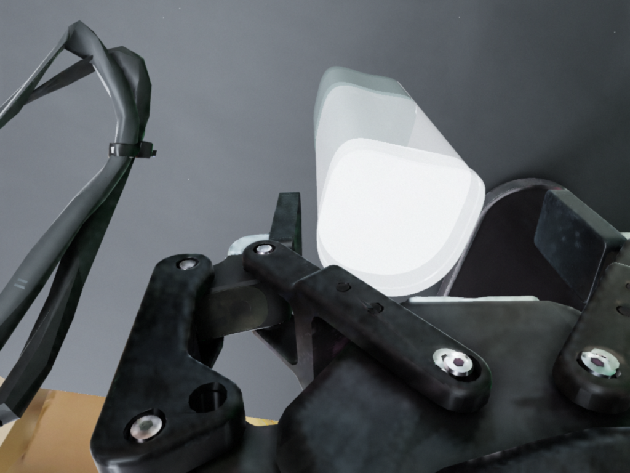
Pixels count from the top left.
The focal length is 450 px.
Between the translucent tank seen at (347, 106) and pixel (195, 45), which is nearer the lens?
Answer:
the translucent tank seen at (347, 106)
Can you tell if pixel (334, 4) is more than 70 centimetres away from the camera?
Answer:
no
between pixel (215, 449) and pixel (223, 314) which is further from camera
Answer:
pixel (223, 314)
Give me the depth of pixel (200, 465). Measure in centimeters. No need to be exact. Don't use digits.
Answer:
seven centimetres
